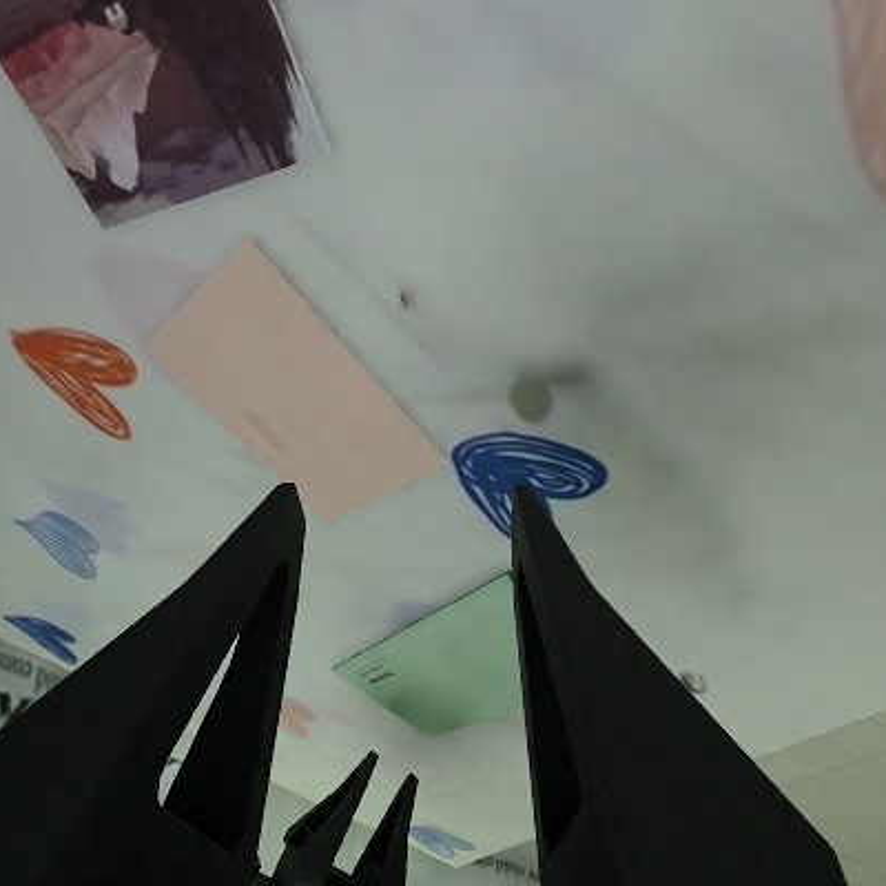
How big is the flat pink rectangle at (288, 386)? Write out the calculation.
True span ≈ 14.0 cm
Opposite edges: (194, 292), (391, 489)
Apparent span = √((391 − 194)² + (489 − 292)²) = 279 px
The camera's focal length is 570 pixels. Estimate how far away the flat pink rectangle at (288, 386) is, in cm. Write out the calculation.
Distance = focal length × true span / apparent span = 570 × 14.0 / 279 = 28.6 cm
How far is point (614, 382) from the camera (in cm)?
24.6
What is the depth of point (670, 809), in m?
0.055
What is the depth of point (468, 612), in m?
0.360
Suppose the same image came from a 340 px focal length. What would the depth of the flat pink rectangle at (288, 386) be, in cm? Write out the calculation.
Distance = focal length × true span / apparent span = 340 × 14.0 / 279 = 17.1 cm
